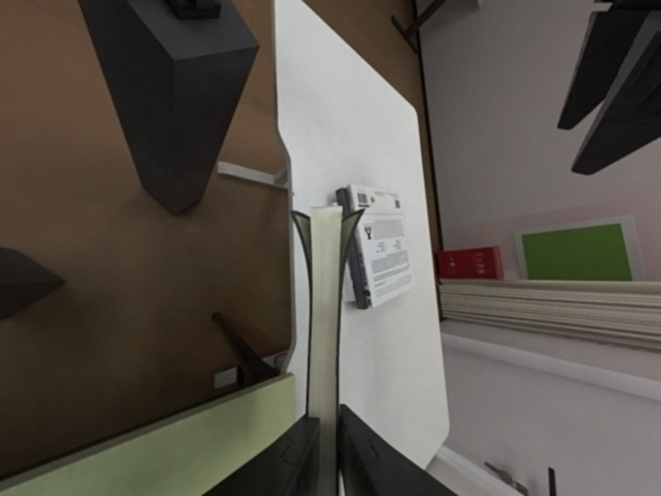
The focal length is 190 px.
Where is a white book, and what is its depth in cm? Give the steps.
Pixel: (370, 232)
Endpoints: (372, 186), (392, 297)
Size in the image = sqrt((392 - 372)^2 + (297 - 186)^2) = 113 px
Actual size: about 25.3 cm
Depth = focal length * actual size / size in the image = 190 * 25.3 / 113 = 42.5 cm
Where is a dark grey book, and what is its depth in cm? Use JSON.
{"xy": [323, 378], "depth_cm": 8.5}
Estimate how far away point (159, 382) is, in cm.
72.7
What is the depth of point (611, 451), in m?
0.680
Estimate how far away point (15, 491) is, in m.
0.156
